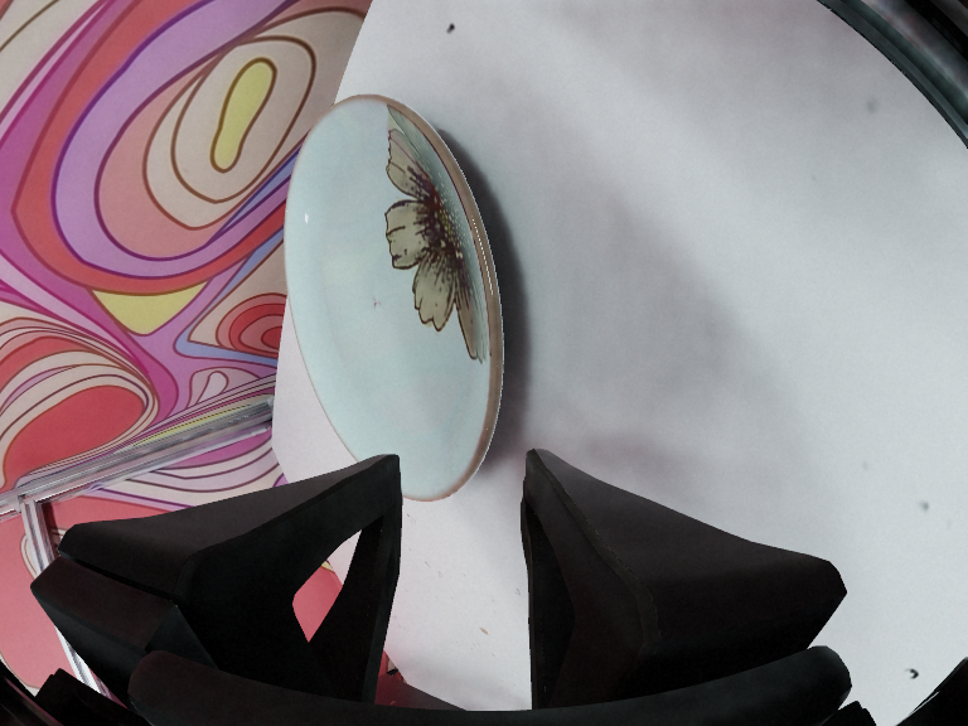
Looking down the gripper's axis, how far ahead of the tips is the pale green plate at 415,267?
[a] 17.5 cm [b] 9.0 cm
[b] 9.0 cm
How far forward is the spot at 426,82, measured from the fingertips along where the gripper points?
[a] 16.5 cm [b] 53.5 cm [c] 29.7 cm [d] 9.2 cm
[d] 9.2 cm
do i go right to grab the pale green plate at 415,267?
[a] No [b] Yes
[a] No
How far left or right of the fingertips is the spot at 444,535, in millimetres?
Left 19 mm
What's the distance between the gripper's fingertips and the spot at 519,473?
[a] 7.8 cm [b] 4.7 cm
[a] 7.8 cm
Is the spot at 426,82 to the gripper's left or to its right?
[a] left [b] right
[a] left
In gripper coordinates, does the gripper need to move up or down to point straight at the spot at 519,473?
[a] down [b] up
[a] down
